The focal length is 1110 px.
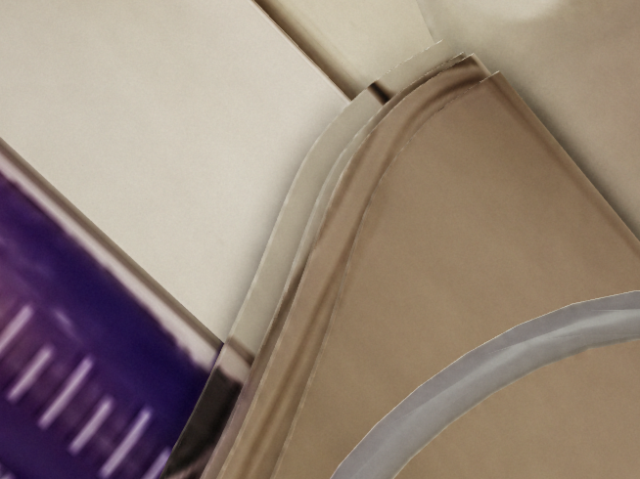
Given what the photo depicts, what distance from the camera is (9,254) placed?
13.2cm

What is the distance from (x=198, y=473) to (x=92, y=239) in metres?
0.033

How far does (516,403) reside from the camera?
180 mm

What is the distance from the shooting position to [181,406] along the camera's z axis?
140 mm

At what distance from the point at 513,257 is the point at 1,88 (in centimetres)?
9.9

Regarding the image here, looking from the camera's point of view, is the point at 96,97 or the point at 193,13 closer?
the point at 96,97

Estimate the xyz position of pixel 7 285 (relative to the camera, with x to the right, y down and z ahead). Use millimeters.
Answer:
(-38, 6, 131)

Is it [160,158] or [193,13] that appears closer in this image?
[160,158]

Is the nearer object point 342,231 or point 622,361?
point 342,231

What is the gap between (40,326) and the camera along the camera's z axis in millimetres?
133

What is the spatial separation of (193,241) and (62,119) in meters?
0.025

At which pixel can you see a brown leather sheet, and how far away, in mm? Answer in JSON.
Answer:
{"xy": [316, 293], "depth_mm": 159}

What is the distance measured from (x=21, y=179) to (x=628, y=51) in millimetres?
130

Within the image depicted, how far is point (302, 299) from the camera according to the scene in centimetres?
15.6

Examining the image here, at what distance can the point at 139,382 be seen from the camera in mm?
138

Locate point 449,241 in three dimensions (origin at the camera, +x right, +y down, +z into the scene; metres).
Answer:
(0.022, 0.000, 0.189)

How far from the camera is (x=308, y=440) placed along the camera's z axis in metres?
0.143

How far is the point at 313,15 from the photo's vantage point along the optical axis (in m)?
0.207
